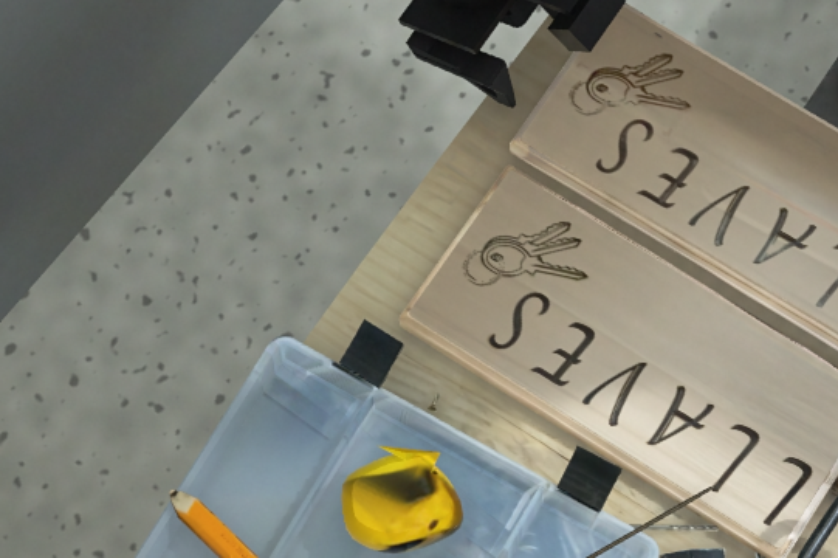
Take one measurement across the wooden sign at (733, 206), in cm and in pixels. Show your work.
Physical size ≈ 13.0 cm
Edges: (697, 266), (796, 104)
Apparent size = √((796 − 697)² + (266 − 104)²) = 190 px
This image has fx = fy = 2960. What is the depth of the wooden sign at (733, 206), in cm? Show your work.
Distance from the camera = focal length × physical size / apparent size = 2960 × 13.0 / 190 = 202.5 cm
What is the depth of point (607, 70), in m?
1.98
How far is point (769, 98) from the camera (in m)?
1.98
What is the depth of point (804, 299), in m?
1.92
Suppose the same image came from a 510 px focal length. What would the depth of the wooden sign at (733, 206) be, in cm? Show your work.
Distance from the camera = focal length × physical size / apparent size = 510 × 13.0 / 190 = 34.9 cm
